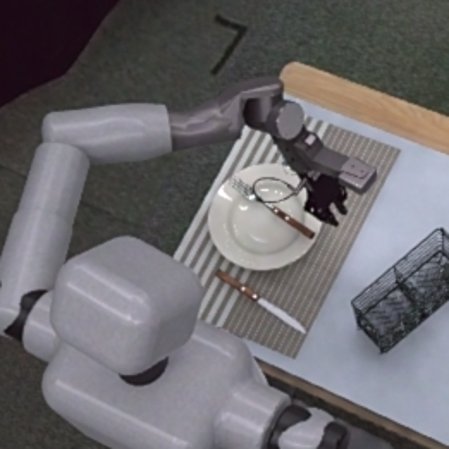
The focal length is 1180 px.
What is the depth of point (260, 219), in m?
2.223
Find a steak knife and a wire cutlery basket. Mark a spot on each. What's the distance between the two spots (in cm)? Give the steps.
Steak knife: pixel (219, 272), depth ≈ 219.2 cm
Wire cutlery basket: pixel (403, 286), depth ≈ 205.7 cm
Difference across the image ≈ 32.7 cm
Depth difference = 219.2 - 205.7 = 13.5 cm
Straight-line distance = sqrt(difference across the image^2 + depth difference^2) = sqrt(32.7^2 + 13.5^2) = 35.4 cm
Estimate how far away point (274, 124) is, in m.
1.836
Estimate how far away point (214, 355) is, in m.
1.546
